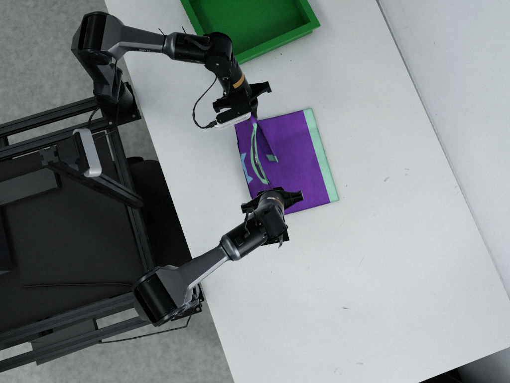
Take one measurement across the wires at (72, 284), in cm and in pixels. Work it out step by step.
True size ≈ 29.9 cm
Edge pixels: (28, 285), (130, 284)
Size in the image = √((130 − 28)² + (285 − 284)²) = 102 px
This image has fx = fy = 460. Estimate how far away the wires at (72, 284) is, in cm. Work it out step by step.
Depth = focal length × true size / size in the image = 460 × 29.9 / 102 = 134.8 cm
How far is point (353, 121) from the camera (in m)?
1.365
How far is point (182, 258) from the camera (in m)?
1.854
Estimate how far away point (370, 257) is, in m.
1.300
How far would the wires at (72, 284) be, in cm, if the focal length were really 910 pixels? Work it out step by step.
Depth = focal length × true size / size in the image = 910 × 29.9 / 102 = 266.8 cm
